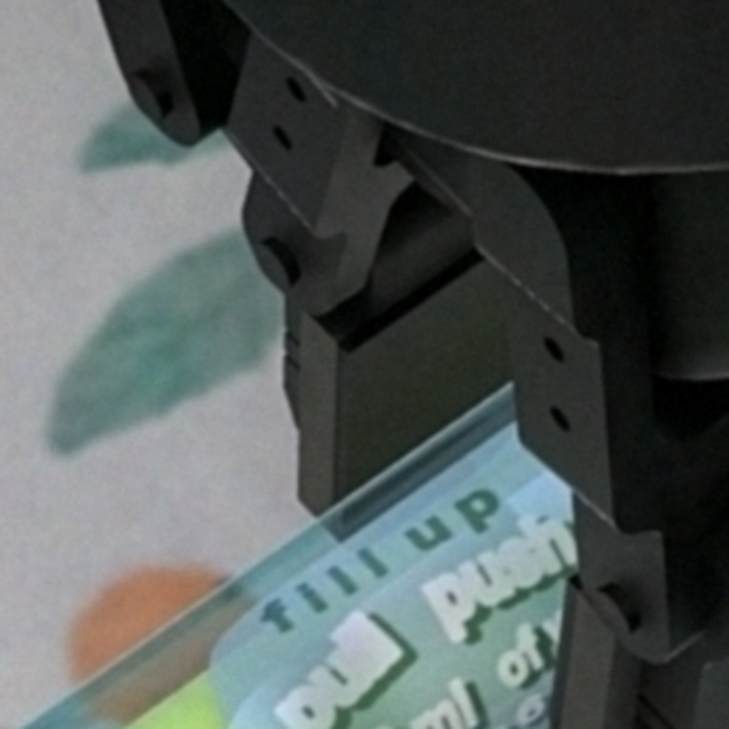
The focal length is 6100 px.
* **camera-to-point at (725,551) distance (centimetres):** 52
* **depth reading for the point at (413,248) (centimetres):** 54
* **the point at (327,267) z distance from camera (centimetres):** 53
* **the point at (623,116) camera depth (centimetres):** 44
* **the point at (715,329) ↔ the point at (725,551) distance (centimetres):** 4
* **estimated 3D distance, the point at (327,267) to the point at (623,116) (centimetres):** 10
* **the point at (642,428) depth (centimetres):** 50
